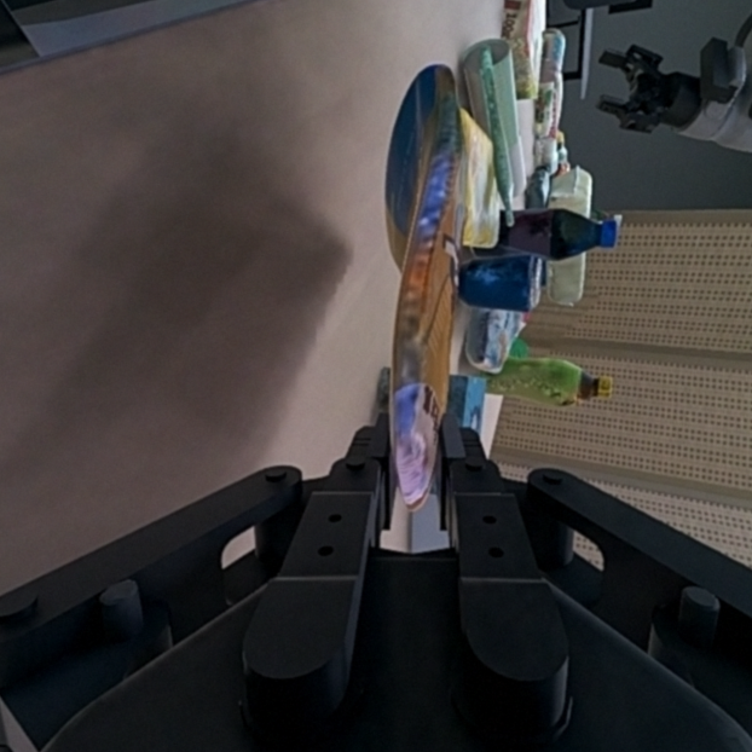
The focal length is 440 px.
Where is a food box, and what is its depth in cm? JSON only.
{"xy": [515, 17], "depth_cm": 59.4}
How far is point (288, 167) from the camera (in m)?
0.21
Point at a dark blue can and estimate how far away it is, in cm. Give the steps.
Position in the image: (504, 276)
Opposite edges: (499, 256), (499, 309)
Apparent size = 309 - 256 = 53 px
Actual size: about 5.9 cm
Distance = focal length * actual size / apparent size = 440 * 5.9 / 53 = 49.0 cm
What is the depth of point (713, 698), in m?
0.06
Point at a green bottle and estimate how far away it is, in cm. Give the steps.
Position in the image: (515, 376)
Opposite edges: (535, 401), (542, 359)
Apparent size = sqrt((542 - 535)^2 + (401 - 359)^2) = 43 px
Actual size: about 6.1 cm
Distance = focal length * actual size / apparent size = 440 * 6.1 / 43 = 62.4 cm
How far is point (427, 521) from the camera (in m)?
0.42
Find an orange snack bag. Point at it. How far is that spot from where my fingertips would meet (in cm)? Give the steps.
Where the fingertips would meet: pixel (417, 448), depth: about 14.9 cm
Orange snack bag: pixel (440, 186), depth: about 13.9 cm
Ahead = object depth - fingertip depth = 13.9 - 14.9 = -1.0 cm
Right of the fingertips: about 0.8 cm
Down from the fingertips: about -8.4 cm
Total distance = sqrt(ahead^2 + right^2 + down^2) = sqrt((-1.0)^2 + 0.8^2 + (-8.4)^2) = 8.5 cm
